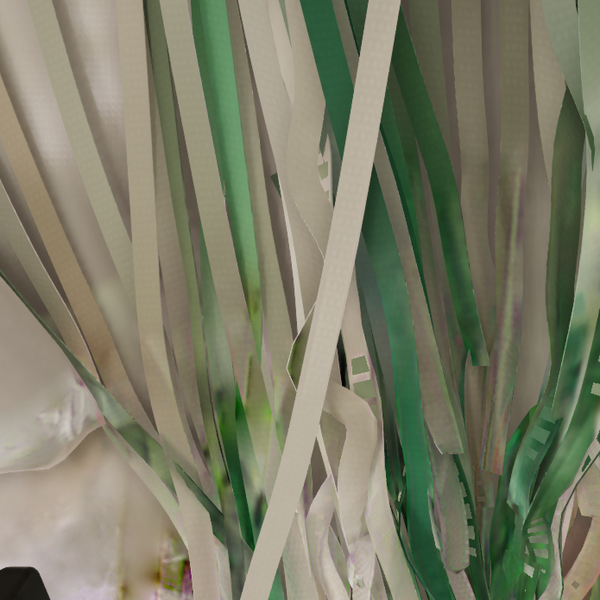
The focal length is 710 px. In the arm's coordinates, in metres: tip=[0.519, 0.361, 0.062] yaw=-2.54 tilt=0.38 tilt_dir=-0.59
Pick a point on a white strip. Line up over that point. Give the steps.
White strip: at (334, 299)
Going straight down, the gripper lands at: (433, 352)
Offset right in the picture ~ -0.031 m
Offset up in the picture ~ 0.019 m
Picture right, in the arm's axes = (cos(yaw), sin(yaw)) = (cos(-2.54), sin(-2.54)) = (-0.824, -0.566)
Picture up, in the arm's axes = (-sin(yaw), cos(yaw)) = (0.566, -0.824)
Move = offset right * picture right + offset up * picture up = -0.031 * (-0.824, -0.566) + 0.019 * (0.566, -0.824) = (0.036, 0.002) m
Goal = tip + move = (0.519, 0.361) + (0.036, 0.002) = (0.555, 0.363) m
Distance to move = sqrt(0.036**2 + 0.002**2) = 0.036 m
Lined up before the move (within 0.02 m)? 0.036 >= 0.02, so no
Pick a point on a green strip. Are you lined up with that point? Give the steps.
Green strip: at (232, 118)
Going straight down, the gripper lands at: (433, 352)
Offset right in the picture ~ -0.071 m
Offset up in the picture ~ 0.074 m
Picture right, in the arm's axes = (cos(yaw), sin(yaw)) = (cos(-2.54), sin(-2.54)) = (-0.824, -0.566)
Picture up, in the arm's axes = (-sin(yaw), cos(yaw)) = (0.566, -0.824)
Move = offset right * picture right + offset up * picture up = -0.071 * (-0.824, -0.566) + 0.074 * (0.566, -0.824) = (0.100, -0.021) m
Goal = tip + move = (0.519, 0.361) + (0.100, -0.021) = (0.619, 0.340) m
Distance to move = sqrt(0.100**2 + (-0.021)**2) = 0.102 m
Lined up (within 0.02 m)? 0.102 >= 0.02, so no
